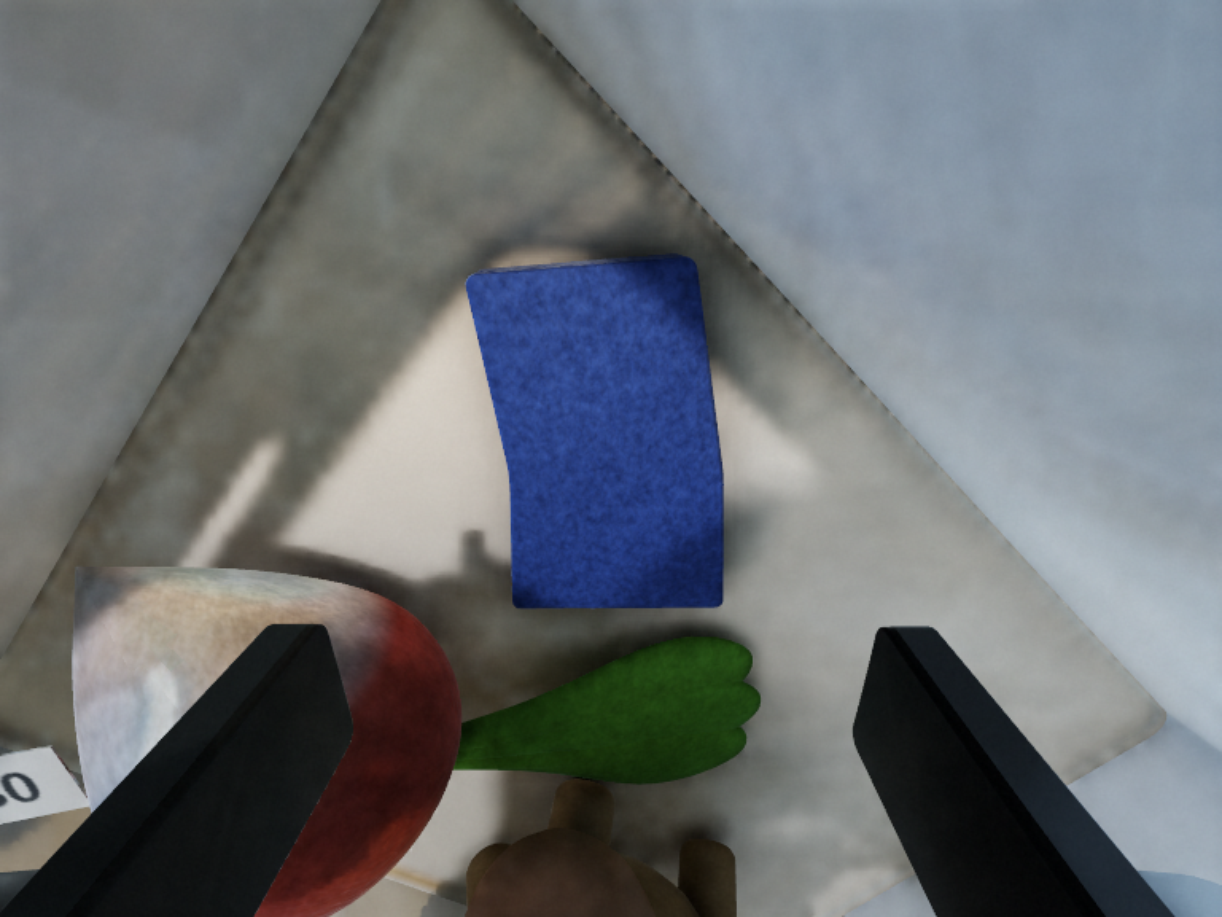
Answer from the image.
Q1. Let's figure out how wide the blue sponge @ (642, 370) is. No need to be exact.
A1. 5 centimeters.

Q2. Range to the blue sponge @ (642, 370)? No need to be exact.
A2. 12 centimeters.

